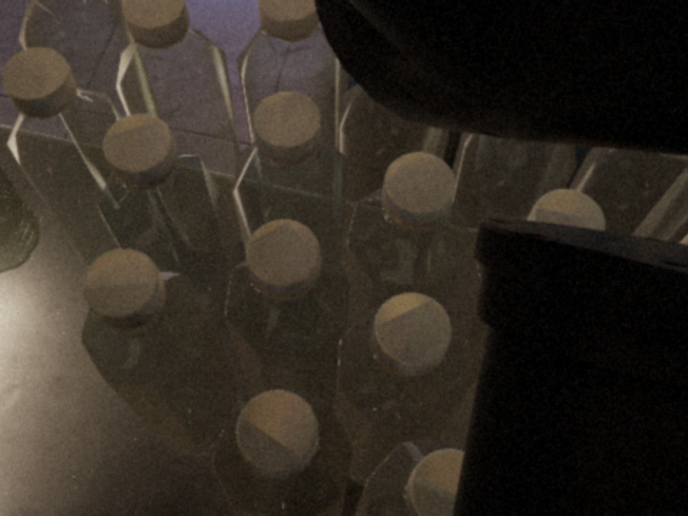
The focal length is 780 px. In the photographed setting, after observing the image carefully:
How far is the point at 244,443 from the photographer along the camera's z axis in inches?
10.75

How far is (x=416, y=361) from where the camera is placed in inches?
11.31

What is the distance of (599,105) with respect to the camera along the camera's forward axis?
123 mm

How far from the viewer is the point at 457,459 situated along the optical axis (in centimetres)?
27.3

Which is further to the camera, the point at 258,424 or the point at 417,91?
the point at 258,424

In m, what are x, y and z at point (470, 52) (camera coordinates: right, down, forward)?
(0.022, -0.036, 0.138)

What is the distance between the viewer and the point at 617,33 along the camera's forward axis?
0.354 feet

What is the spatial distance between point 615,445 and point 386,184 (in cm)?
17.9

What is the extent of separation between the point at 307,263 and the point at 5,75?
0.526ft

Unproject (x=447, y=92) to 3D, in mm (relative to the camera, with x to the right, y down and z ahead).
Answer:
(21, -33, 157)

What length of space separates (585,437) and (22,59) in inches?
11.45

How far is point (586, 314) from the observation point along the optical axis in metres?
0.155

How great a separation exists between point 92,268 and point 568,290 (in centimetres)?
20.2

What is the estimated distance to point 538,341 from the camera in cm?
16.3

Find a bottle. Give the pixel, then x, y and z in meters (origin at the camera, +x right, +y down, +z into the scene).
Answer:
[174,403], at (-0.079, 0.068, 0.360)

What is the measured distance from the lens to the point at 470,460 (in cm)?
18.7

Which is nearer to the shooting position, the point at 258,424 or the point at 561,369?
the point at 561,369

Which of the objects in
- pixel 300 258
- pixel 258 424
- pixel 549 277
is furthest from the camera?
pixel 300 258
